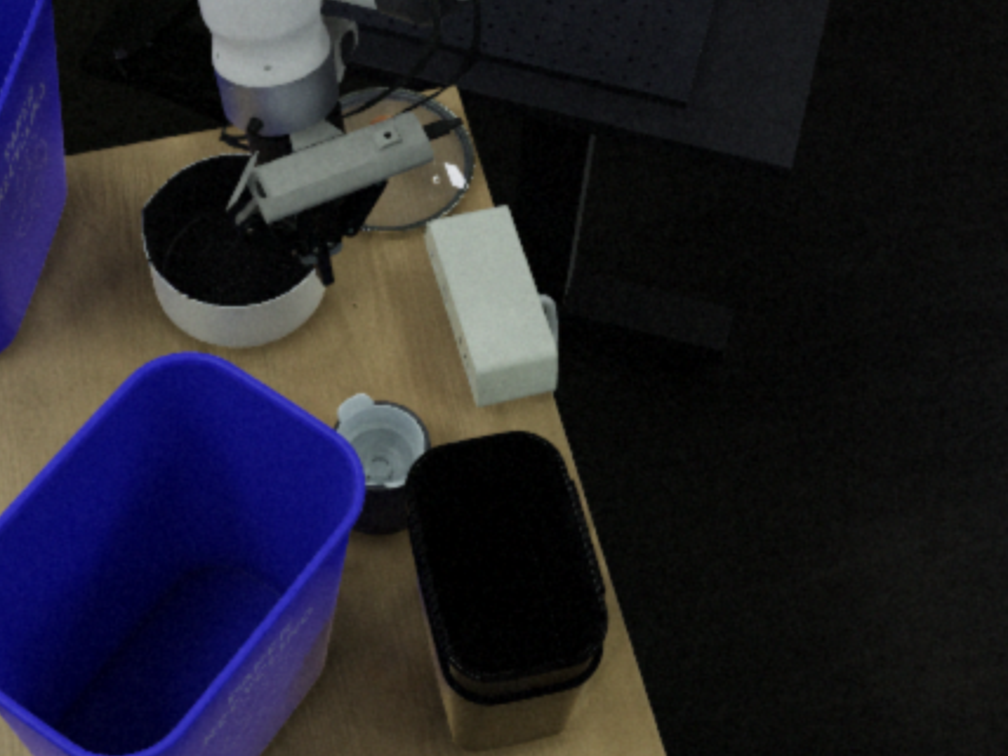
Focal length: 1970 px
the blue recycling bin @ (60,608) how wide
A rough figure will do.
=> Best guess: 0.3 metres.
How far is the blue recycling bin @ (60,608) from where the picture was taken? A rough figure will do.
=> 1.5 metres from the camera.
